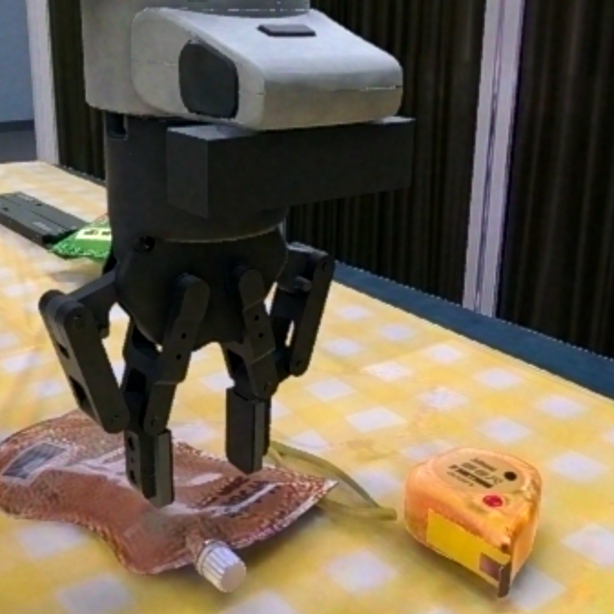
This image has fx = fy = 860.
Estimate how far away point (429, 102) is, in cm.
122.6
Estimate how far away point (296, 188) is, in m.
0.29
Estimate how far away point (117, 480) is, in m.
0.46
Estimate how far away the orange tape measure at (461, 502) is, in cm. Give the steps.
True size ≈ 6.5 cm
Edge pixels: (408, 474), (533, 540)
Size in pixels = √((533 − 408)² + (540 − 474)²) = 141 px
Depth = focal length × true size / size in pixels = 860 × 6.5 / 141 = 39.6 cm
